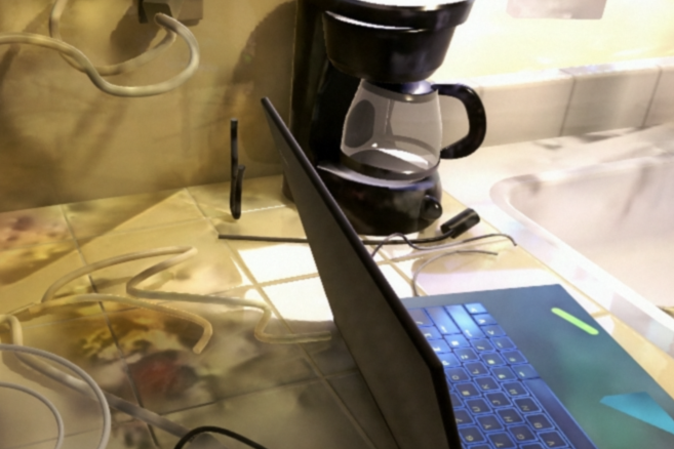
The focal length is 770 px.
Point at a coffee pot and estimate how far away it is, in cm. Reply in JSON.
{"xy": [397, 128], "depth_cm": 81.3}
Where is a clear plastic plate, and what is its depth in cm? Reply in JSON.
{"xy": [44, 398], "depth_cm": 57.7}
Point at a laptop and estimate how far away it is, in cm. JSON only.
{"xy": [575, 430], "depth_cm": 56.8}
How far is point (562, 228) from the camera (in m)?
1.034
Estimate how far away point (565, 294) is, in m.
0.719
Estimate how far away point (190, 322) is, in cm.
71.3
